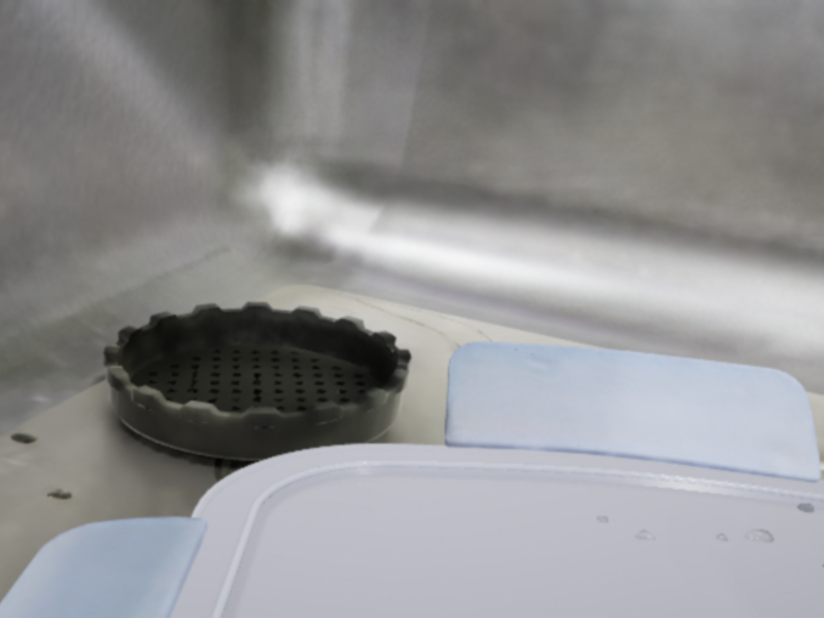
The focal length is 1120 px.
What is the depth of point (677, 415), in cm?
23.8
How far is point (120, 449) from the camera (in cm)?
25.0
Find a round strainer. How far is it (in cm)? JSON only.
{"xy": [271, 359], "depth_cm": 29.9}
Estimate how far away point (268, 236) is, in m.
0.40
